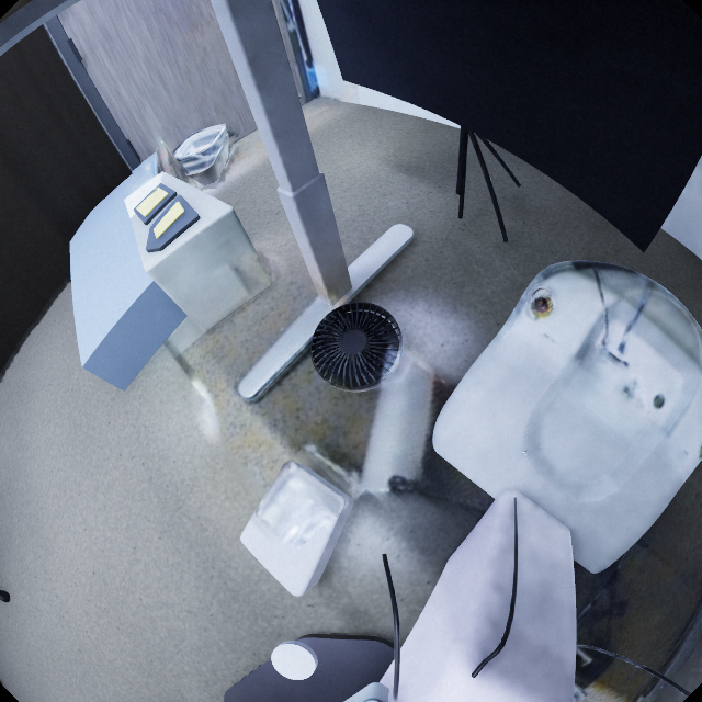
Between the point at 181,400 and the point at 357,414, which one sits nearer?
the point at 357,414

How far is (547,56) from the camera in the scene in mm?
346

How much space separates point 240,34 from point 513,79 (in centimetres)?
49.6

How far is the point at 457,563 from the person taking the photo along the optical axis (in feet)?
1.610

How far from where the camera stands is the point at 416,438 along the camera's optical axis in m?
0.693

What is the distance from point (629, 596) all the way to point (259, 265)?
127.0 cm

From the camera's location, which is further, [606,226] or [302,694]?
[606,226]

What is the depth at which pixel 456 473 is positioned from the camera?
0.645 m

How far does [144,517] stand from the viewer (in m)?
0.684

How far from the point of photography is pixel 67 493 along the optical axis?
736 mm

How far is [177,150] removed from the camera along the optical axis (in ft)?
4.037

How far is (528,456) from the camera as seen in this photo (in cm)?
57.6

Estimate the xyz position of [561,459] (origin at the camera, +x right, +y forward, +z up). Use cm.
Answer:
(42.8, 56.1, -22.0)

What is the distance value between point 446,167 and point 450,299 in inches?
24.65

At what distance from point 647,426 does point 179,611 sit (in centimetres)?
112.8

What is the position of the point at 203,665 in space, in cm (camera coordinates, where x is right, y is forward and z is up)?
(-35.9, 49.3, -76.4)

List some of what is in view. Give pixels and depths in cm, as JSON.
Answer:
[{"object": "floor fan", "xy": [354, 348], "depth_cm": 71.3}, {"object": "four-sided yellow-topped block", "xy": [146, 208], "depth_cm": 73.3}]

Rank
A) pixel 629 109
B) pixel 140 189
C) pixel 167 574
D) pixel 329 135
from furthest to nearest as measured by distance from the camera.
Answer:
1. pixel 329 135
2. pixel 140 189
3. pixel 167 574
4. pixel 629 109
